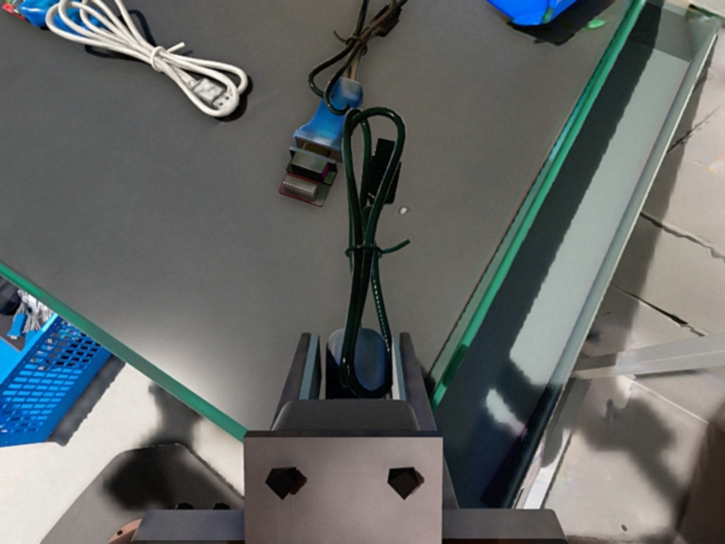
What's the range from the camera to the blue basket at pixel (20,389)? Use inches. I'd say 34.2 inches.
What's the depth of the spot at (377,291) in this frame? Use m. I'd say 0.159 metres.
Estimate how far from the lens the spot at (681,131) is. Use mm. Looks like 436 millimetres.
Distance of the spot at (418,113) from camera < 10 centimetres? no
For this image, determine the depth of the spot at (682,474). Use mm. 987 millimetres.
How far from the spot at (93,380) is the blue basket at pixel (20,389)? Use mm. About 206 millimetres.
